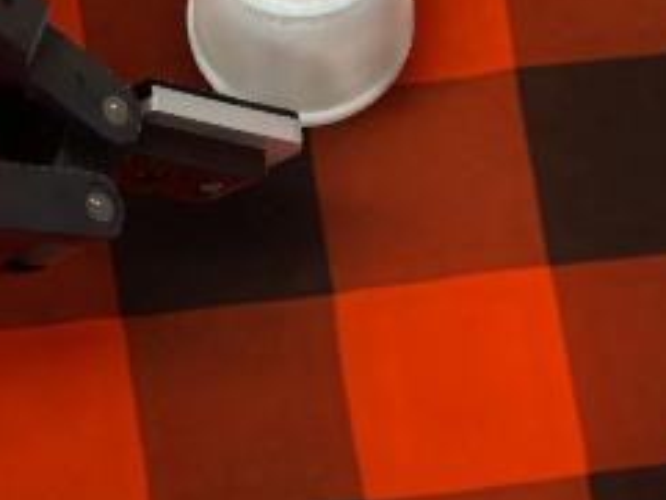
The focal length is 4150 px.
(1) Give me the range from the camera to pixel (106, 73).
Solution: about 70.6 cm
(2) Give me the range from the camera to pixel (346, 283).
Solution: about 77.4 cm
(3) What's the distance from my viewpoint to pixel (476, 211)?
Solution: about 77.9 cm
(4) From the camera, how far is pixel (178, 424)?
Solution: about 76.5 cm
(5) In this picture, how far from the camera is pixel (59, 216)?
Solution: about 68.7 cm
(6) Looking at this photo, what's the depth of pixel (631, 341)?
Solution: about 77.0 cm
